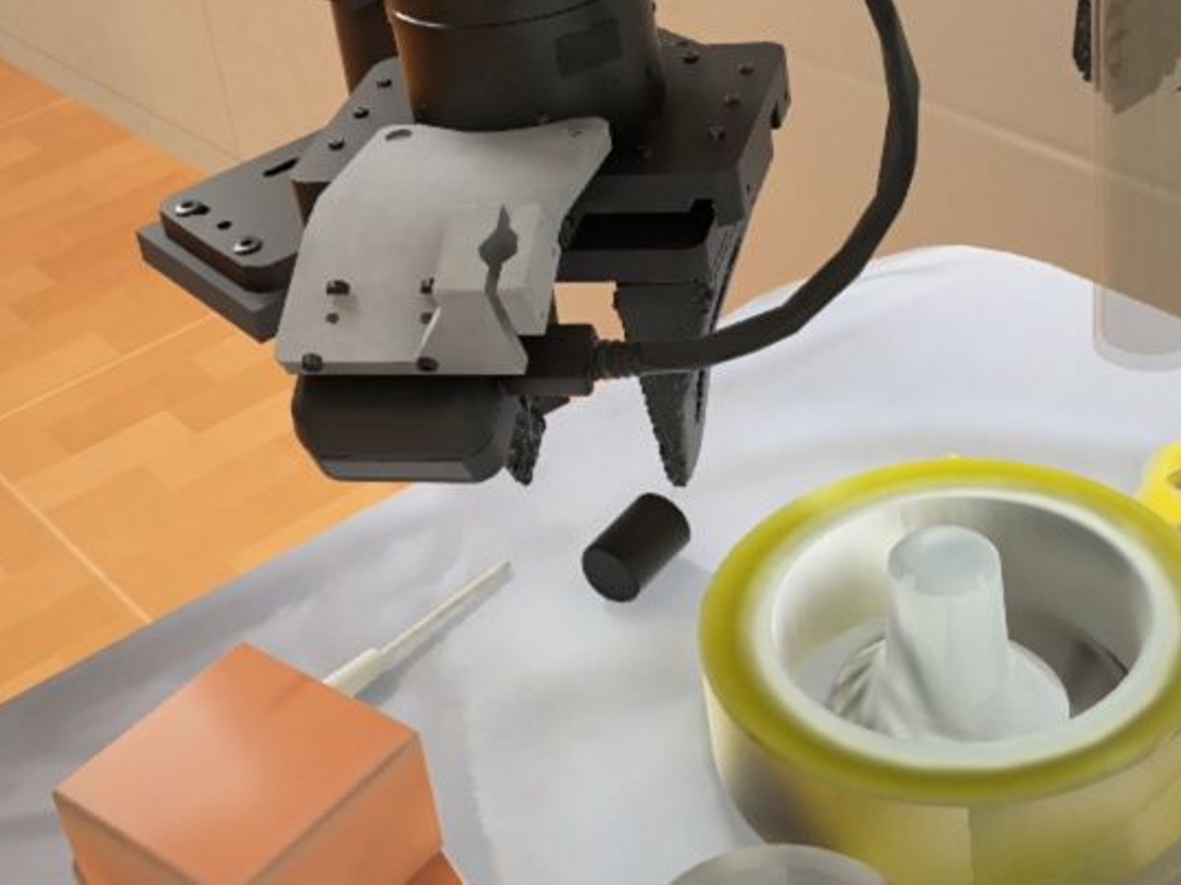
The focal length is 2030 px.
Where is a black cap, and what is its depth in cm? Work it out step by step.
Pixel: (634, 566)
Edge pixels: (595, 589), (676, 507)
Span in pixels = sqrt((676 - 595)**2 + (589 - 507)**2) = 115 px
True span ~ 3.0 cm
Depth = focal length * true span / span in pixels = 2030 * 3.0 / 115 = 53.0 cm
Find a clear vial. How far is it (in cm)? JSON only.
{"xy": [1127, 161], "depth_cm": 28.6}
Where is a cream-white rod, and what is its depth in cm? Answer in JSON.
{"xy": [353, 675], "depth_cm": 49.9}
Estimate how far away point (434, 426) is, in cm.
39.0
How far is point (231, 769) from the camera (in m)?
0.338
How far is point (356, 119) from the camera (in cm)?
46.9
